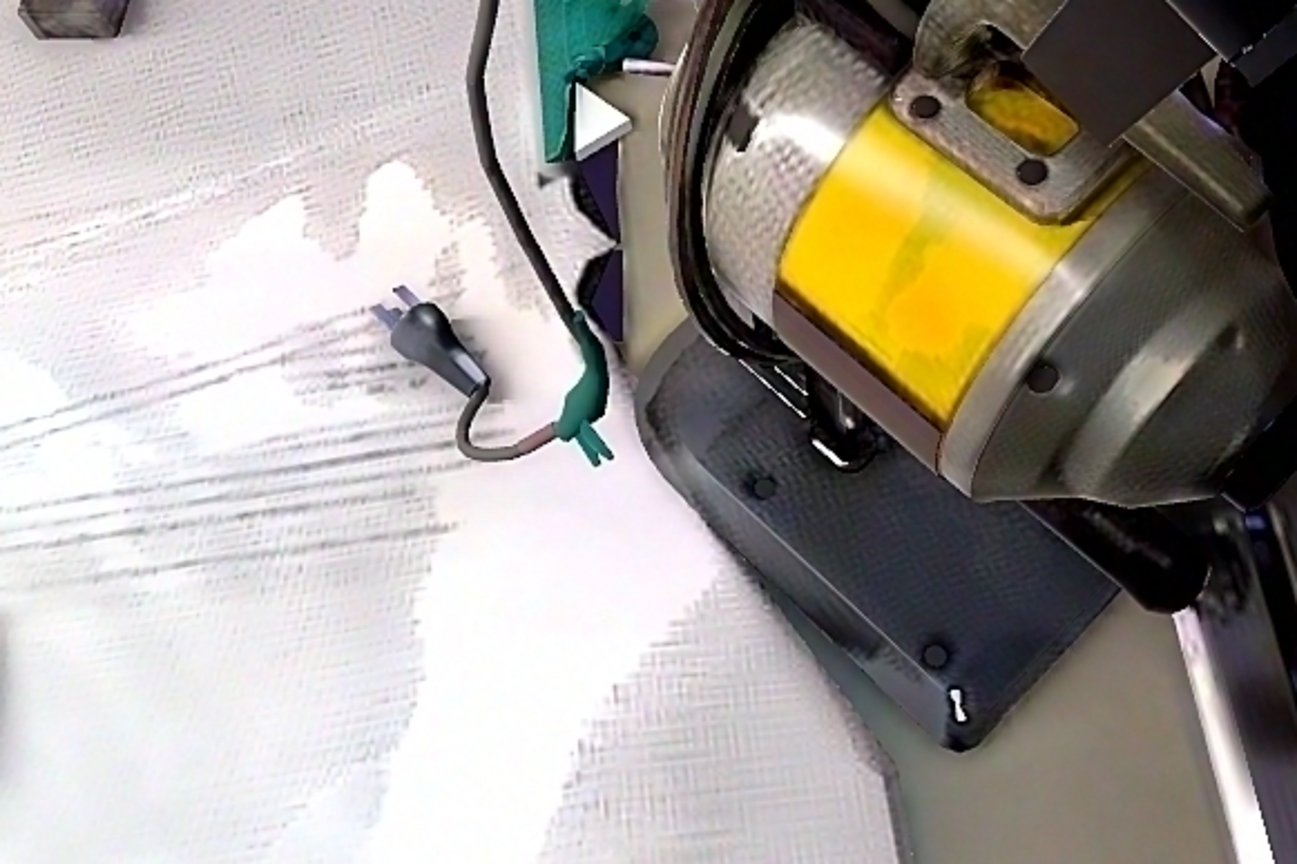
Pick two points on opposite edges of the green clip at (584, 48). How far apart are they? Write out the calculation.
Physical span ≈ 6.0 cm
Endpoints: (538, 52), (656, 43)
Span in pixels = √((656 - 538)² + (52 - 43)²) = 118 px
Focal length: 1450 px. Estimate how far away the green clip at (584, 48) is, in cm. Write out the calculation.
Depth = focal length × physical span / span in pixels = 1450 × 6.0 / 118 = 73.7 cm
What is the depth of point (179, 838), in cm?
57.4
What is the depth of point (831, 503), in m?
0.61
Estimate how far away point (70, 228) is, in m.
0.71
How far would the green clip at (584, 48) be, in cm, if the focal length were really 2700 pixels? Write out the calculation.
Depth = focal length × physical span / span in pixels = 2700 × 6.0 / 118 = 137.3 cm
